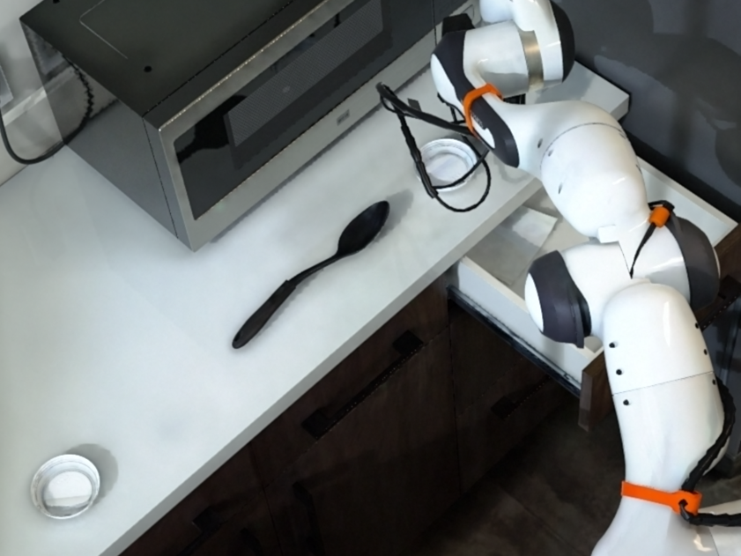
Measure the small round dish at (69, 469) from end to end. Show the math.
True size ~ 9.2 cm
Endpoints: (30, 486), (99, 486)
Size in pixels = 99 - 30 = 69 px
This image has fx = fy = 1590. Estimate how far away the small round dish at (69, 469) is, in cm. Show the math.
Distance = focal length * true size / size in pixels = 1590 * 9.2 / 69 = 212.0 cm
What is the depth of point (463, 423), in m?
2.704
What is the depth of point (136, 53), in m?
2.143
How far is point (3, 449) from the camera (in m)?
2.169
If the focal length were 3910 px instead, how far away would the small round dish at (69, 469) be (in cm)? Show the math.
Distance = focal length * true size / size in pixels = 3910 * 9.2 / 69 = 521.3 cm
